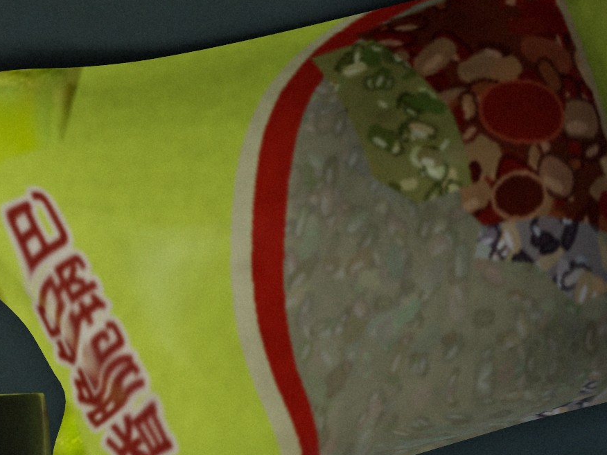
Operator: how far the spot at pixel (202,173) from the yellow snack bag at (271,274)
Report lengths in inches.
Robot: roughly 1.1 inches
Operator: Checking: how far is the spot at pixel (317,116) from the spot at pixel (492,83)? Report lengths in inches.
Robot: roughly 1.6 inches
Operator: Where along the depth axis is the yellow snack bag at (271,274), counting from the camera? Report lengths in inches.
Robot: roughly 7.9 inches
Operator: distance camera the spot at pixel (492,83)
Report lengths in inches.
Robot: roughly 7.8 inches
Operator: What's the camera's distance to the spot at pixel (569,132)? Report lengths in inches.
Robot: roughly 8.0 inches
Operator: Estimate depth: the spot at pixel (573,50). Report lengths in inches.
Robot: roughly 8.2 inches
Operator: Depth to the spot at pixel (189,48), please. Report lengths in inches.
Robot: roughly 8.9 inches
Operator: Is the camera more than 4 inches away from the spot at pixel (317,116)? Write 1 for yes and 0 for no.
Robot: 1
